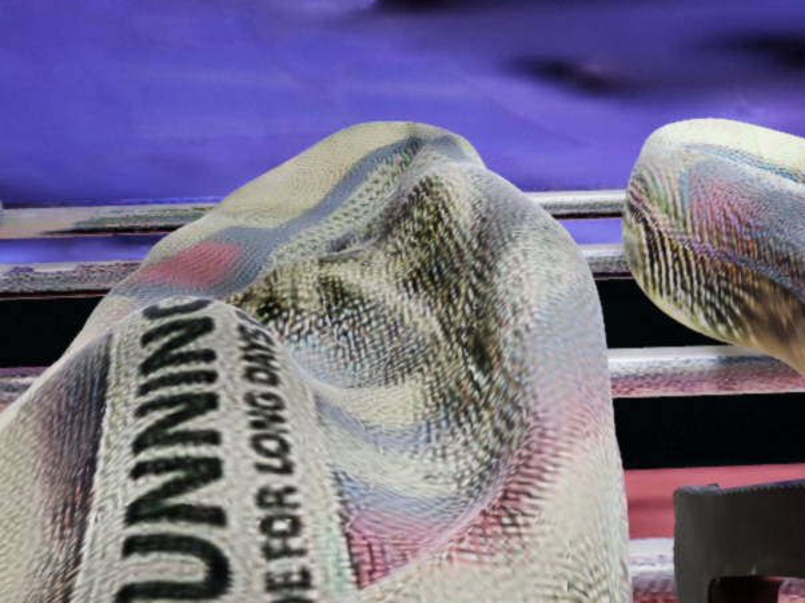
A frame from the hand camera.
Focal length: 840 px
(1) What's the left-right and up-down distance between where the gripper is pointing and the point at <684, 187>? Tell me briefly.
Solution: About 3.2 in right and 1.7 in up.
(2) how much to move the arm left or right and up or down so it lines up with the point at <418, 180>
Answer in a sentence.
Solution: Jog 0.6 in right and 1.7 in up.
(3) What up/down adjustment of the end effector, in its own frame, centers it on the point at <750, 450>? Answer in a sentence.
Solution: Move 4.0 in down.
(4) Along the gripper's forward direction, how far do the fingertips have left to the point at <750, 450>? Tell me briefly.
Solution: Approx. 15.1 in.
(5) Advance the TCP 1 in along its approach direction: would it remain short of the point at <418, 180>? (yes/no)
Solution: yes
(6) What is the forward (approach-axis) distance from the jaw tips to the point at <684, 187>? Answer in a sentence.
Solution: That'd be 4.7 in.
